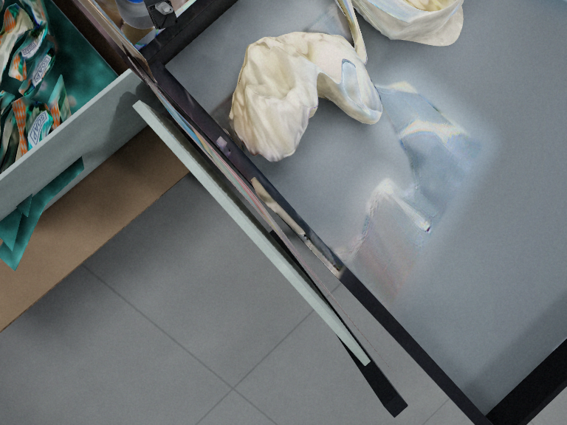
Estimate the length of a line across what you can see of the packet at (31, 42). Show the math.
Real span ≈ 8.8 cm
Endpoints: (14, 78), (43, 21)
Span in pixels = sqrt((43 - 14)^2 + (78 - 21)^2) = 64 px
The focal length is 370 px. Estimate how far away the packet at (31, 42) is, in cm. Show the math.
Distance from the camera = focal length * real span / span in pixels = 370 * 8.8 / 64 = 50.9 cm
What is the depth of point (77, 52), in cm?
57.4
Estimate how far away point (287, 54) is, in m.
0.558
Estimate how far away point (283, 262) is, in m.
0.507
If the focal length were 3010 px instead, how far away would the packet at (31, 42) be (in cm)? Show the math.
Distance from the camera = focal length * real span / span in pixels = 3010 * 8.8 / 64 = 413.9 cm
